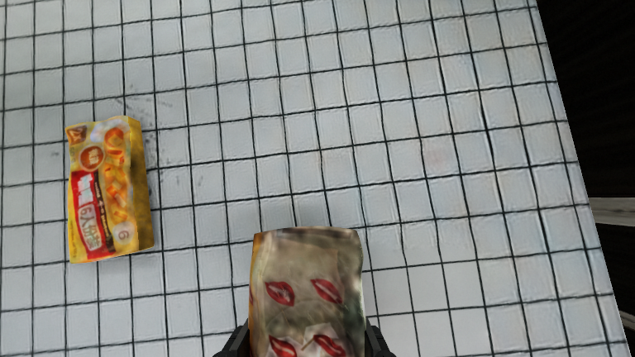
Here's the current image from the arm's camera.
The gap from the gripper tips to the yellow snack box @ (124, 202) is around 8.8 inches.
